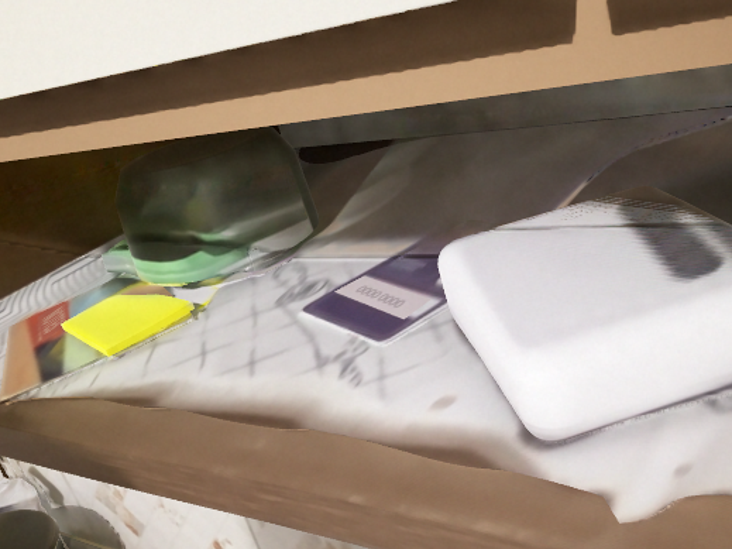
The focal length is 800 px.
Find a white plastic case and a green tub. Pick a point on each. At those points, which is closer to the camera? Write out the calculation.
White plastic case: at (566, 328), depth ~ 17.5 cm
Green tub: at (213, 188), depth ~ 31.9 cm
Compare the depths: 17.5 < 31.9
Closer: white plastic case
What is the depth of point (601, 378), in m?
0.176
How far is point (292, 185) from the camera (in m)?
0.342
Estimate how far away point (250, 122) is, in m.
0.148
